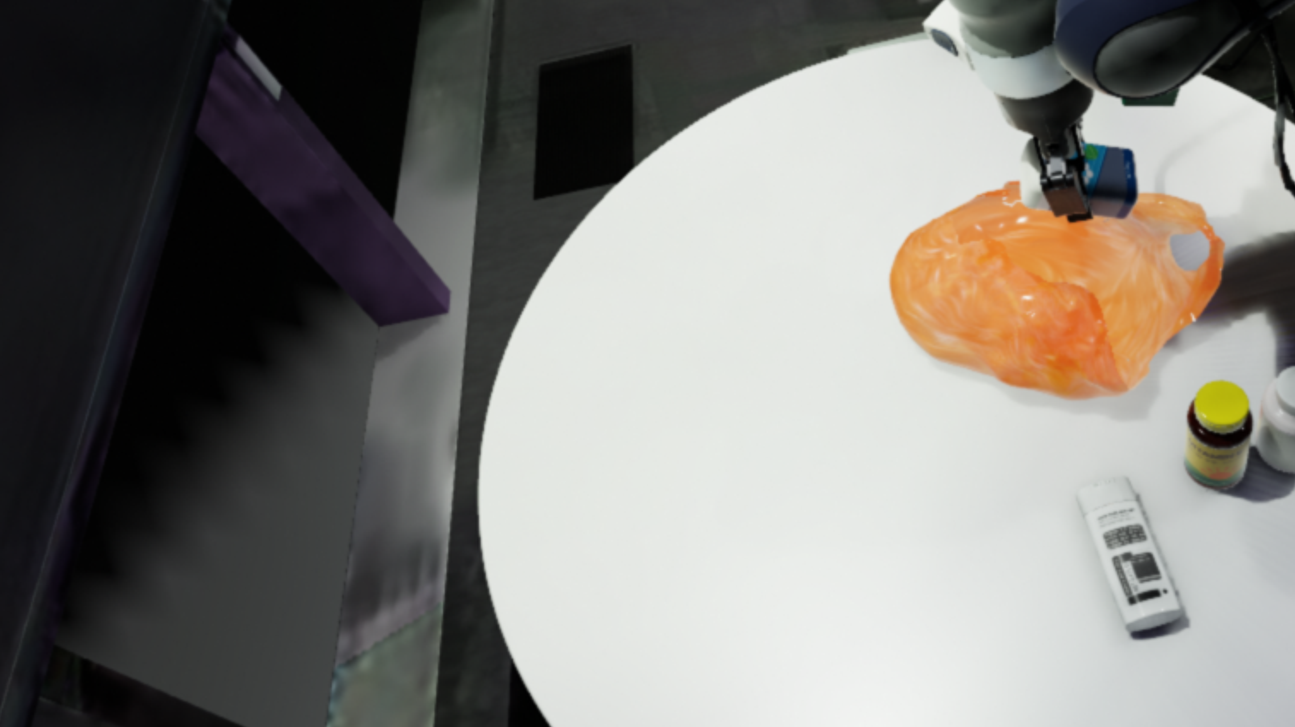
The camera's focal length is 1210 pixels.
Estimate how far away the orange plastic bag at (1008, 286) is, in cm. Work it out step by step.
Physical size ≈ 28.8 cm
Edges: (889, 275), (1205, 305)
Size in pixels = √((1205 − 889)² + (305 − 275)²) = 317 px
Distance from the camera = focal length × physical size / size in pixels = 1210 × 28.8 / 317 = 109.9 cm
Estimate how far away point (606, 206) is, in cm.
135.2
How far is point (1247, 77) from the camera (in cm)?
255.2
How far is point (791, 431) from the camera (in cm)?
113.0
